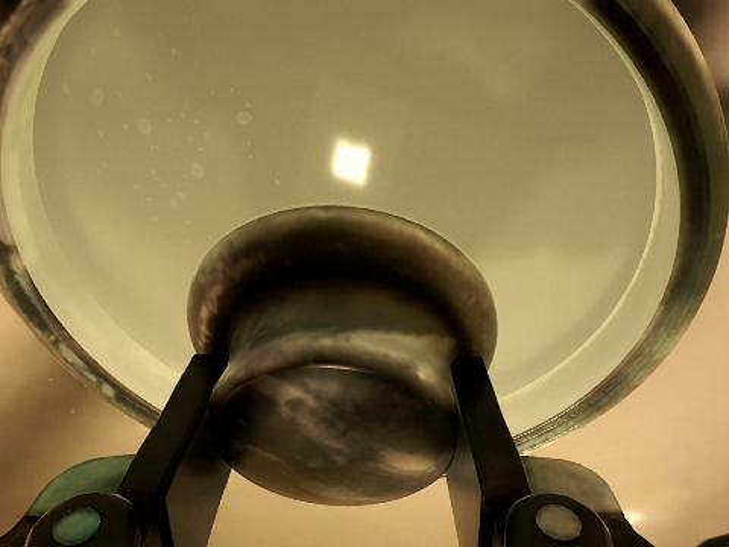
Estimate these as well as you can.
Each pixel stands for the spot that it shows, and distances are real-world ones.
need distance pixel column 333, row 377 to pixel column 659, row 411
14.1 cm
Tell me the distance from the viewpoint to pixel column 659, row 411.
17.7 cm
How far is pixel column 283, row 482 from where the picture was taken?
9.7 cm
ok so pixel column 333, row 315 and pixel column 38, row 470, which one is further away from the camera in this shot
pixel column 38, row 470
Distance of pixel column 38, row 470 relative to pixel column 283, row 482?
12.7 cm
is the camera less than 20 cm away from pixel column 333, row 377
(Y/N)
Y
